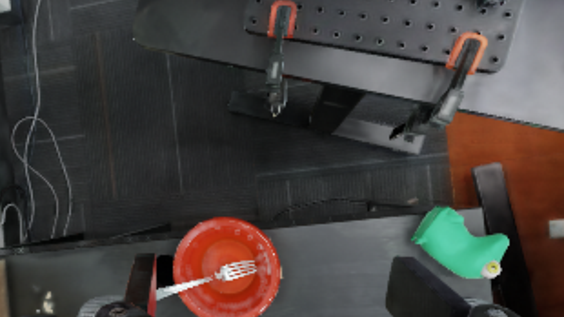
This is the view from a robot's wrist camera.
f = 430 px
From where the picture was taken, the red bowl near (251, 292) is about seventy-one centimetres away.
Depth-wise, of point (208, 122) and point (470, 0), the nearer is point (470, 0).
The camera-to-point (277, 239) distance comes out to seventy-three centimetres.
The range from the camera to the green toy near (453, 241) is sixty-eight centimetres.
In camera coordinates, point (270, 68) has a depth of fifty-two centimetres.
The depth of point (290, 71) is fifty-seven centimetres.
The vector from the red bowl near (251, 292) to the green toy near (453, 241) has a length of thirty-one centimetres.
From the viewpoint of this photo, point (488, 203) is one hundred forty-one centimetres away.
